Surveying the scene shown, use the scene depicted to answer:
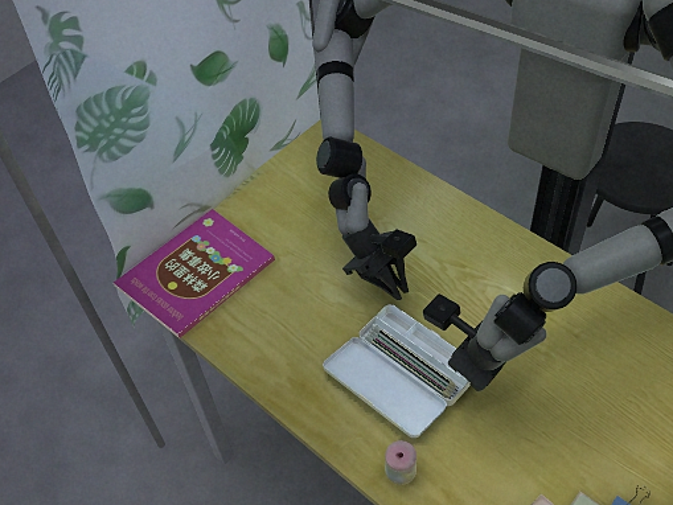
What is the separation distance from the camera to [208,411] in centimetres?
182.9

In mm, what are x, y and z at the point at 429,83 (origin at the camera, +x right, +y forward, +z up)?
(348, 2941, 632)

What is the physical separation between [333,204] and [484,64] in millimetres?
1880

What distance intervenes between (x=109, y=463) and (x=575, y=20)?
157.5 cm

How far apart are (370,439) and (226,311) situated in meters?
0.364

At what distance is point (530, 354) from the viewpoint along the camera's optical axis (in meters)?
1.336

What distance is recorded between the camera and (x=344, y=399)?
4.285 feet

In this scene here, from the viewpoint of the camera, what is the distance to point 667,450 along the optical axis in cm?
121.3

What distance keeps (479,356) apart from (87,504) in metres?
1.301

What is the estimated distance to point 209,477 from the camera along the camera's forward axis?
2020 millimetres

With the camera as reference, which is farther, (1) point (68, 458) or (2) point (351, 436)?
(1) point (68, 458)

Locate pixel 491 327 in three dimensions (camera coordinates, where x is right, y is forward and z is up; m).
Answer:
(0.215, 1.087, -0.104)

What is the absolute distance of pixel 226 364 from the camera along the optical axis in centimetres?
136.4

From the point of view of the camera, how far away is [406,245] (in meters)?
1.237

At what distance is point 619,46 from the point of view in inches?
46.87

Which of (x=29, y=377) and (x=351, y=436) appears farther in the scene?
(x=29, y=377)

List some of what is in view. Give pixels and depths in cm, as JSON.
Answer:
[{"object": "magenta book", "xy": [191, 284], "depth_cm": 146.0}, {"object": "white pencil case", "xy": [357, 360], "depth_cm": 132.8}]

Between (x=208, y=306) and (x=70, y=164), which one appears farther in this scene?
(x=70, y=164)
